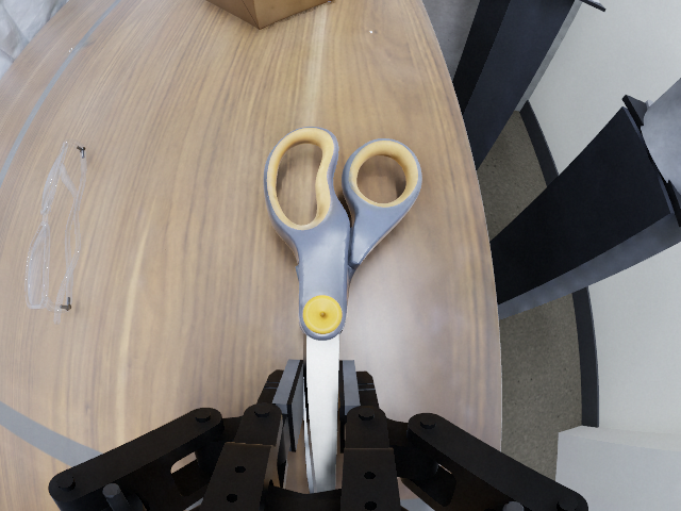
**Question:** How deep is the clear glasses relative to the fingertips, in the gripper's pointing direction?
A: 0.6 cm B: 2.9 cm C: 1.3 cm
**Answer:** B

**Question:** Alignment to the clear glasses, two components please: lateral and vertical.
A: 19.3 cm to the right and 5.9 cm up B: 19.3 cm to the left and 5.9 cm down C: 19.3 cm to the left and 5.9 cm up D: 19.3 cm to the right and 5.9 cm down
**Answer:** C

